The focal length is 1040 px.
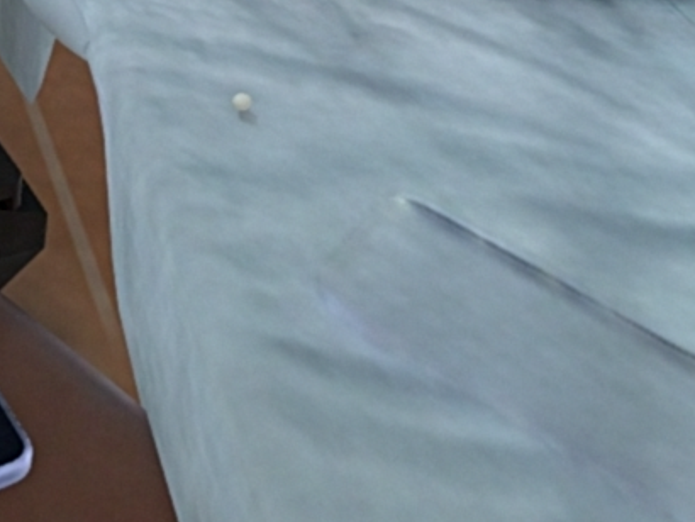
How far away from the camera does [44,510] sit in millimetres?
430

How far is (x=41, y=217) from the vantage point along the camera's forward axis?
1.192 ft

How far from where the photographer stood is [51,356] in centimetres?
48.7

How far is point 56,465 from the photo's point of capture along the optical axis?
447mm

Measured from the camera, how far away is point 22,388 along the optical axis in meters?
0.470
